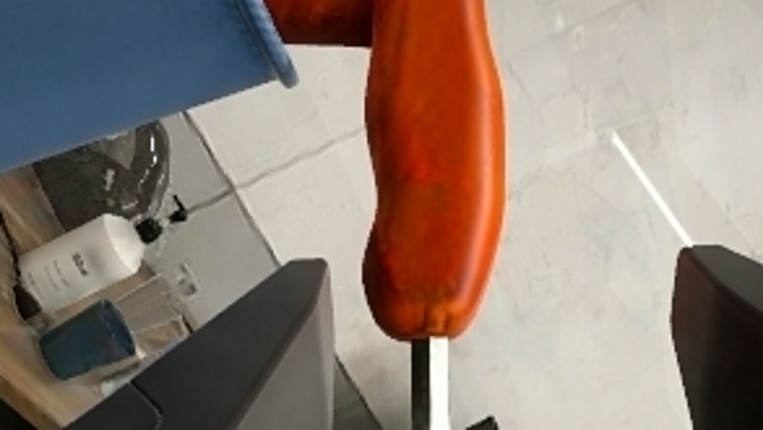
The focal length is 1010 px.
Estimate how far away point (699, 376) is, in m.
0.100
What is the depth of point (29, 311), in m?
1.080
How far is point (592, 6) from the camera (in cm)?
168.3
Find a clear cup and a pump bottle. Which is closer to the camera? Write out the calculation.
Clear cup: pixel (152, 298), depth ~ 139.6 cm
Pump bottle: pixel (108, 235), depth ~ 112.1 cm
Comparison: 112.1 < 139.6
Answer: pump bottle
